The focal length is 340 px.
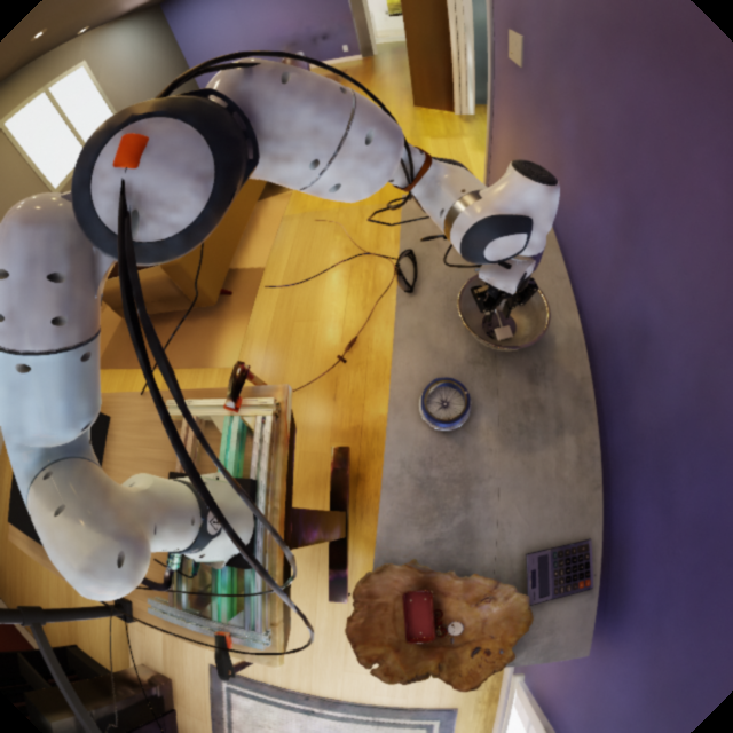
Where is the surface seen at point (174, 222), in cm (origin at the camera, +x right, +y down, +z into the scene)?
(-9.9, -7.5, 14.4)

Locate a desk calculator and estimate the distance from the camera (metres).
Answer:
(545, 580), 0.457 metres

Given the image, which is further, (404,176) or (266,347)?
(266,347)

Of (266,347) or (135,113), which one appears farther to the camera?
(266,347)

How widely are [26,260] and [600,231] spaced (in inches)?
33.55

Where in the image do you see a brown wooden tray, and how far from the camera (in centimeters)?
(510,614), 43.2 centimeters

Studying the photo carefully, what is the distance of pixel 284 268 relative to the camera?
1949 mm

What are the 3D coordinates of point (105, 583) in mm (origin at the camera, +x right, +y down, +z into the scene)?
(-221, 184, 182)

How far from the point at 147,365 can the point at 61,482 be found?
0.756 feet

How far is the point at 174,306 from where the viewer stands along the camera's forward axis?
1.80 m

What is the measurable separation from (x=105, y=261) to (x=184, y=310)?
6.717 feet

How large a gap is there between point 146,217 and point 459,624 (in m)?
0.68

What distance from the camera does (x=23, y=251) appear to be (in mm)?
127

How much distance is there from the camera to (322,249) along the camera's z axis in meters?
1.96

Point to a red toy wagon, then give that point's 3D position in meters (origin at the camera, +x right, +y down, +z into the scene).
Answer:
(416, 605), at (0.084, 0.404, 0.467)

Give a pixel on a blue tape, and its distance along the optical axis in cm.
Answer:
(457,387), 64.0 cm

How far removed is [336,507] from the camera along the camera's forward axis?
1199mm

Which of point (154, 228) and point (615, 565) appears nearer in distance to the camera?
point (154, 228)

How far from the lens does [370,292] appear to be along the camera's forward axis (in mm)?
1752

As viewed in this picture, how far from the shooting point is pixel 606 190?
0.49 meters

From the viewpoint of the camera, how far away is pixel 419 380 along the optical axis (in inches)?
26.98
